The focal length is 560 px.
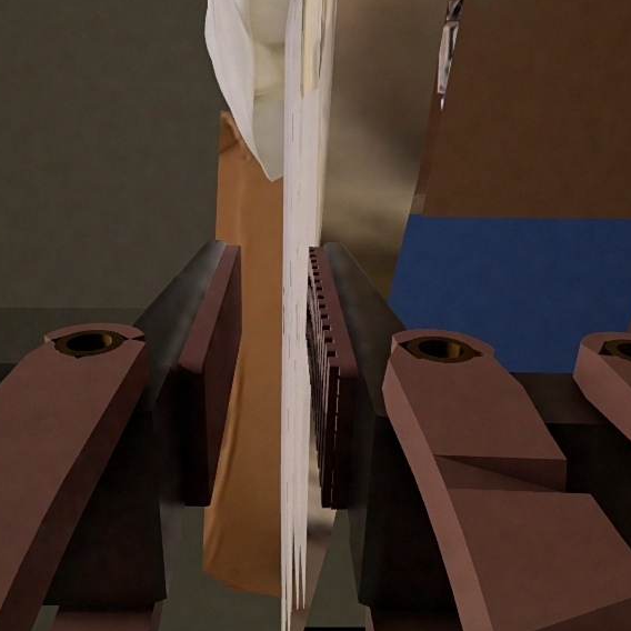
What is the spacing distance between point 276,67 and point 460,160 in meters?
0.881

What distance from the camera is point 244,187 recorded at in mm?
527

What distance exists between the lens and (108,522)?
0.051 m

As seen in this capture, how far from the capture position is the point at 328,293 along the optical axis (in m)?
0.085

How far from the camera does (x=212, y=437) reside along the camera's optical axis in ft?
0.224

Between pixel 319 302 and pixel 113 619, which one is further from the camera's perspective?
pixel 319 302

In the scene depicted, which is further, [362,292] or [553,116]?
[553,116]

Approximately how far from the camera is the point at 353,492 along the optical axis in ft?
0.203

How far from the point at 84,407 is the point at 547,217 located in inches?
50.36

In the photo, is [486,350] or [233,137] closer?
[486,350]

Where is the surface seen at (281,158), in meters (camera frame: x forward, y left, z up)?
(0.362, 0.022, 0.100)

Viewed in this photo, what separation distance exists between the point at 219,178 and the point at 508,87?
711mm

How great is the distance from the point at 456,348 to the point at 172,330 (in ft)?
0.109

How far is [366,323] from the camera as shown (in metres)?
0.071

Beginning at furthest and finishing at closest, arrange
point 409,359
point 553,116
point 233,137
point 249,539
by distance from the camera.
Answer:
1. point 553,116
2. point 233,137
3. point 249,539
4. point 409,359

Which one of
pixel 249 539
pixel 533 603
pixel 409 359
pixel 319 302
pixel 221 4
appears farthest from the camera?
pixel 249 539

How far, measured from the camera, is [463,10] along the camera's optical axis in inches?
37.26

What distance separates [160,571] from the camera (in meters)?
0.054

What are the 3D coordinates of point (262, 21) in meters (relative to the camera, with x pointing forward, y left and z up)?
(0.291, 0.027, 0.150)

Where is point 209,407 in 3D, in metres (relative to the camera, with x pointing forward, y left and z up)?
(0.065, 0.012, -0.011)

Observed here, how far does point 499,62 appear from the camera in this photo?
1.001m

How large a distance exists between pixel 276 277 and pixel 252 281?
20mm

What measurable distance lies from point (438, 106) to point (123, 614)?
1.577m
